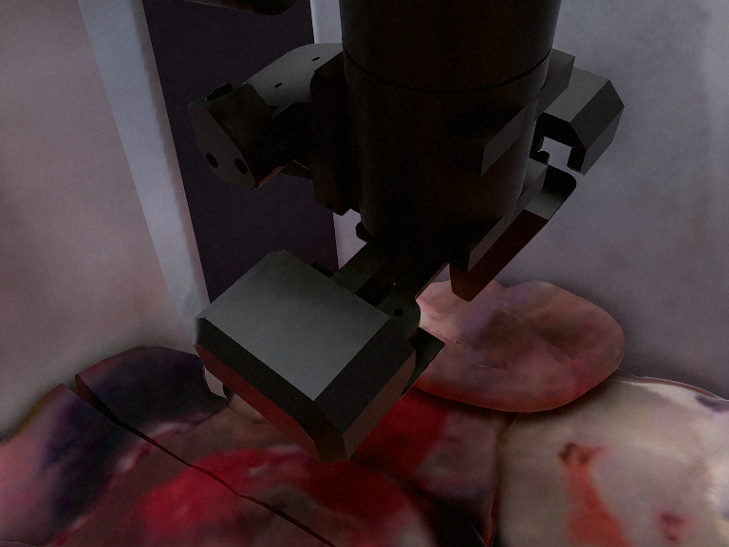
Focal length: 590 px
Next: point (440, 346) or point (457, 396), which is closer to the camera? Reply in plain English. Answer: Point (440, 346) sits closer.
Next: point (625, 301) or point (381, 47), which is closer to the camera? Reply in plain English. Answer: Point (381, 47) sits closer.
How far apart are point (19, 425) and point (51, 294) in real space, point to point? Reply in plain English. Answer: approx 6.5 cm
